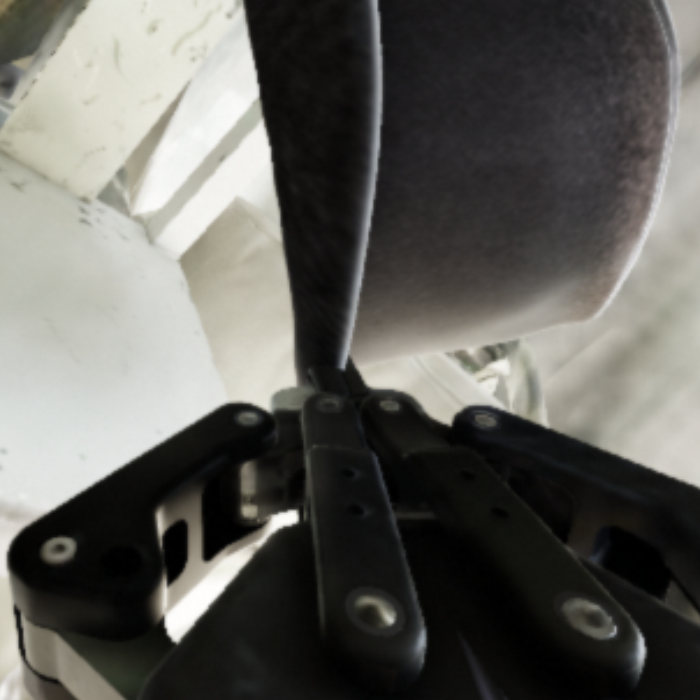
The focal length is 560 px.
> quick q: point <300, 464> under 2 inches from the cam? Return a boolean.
False
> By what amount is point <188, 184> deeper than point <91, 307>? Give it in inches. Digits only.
4.9
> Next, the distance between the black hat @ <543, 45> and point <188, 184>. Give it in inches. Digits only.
13.8
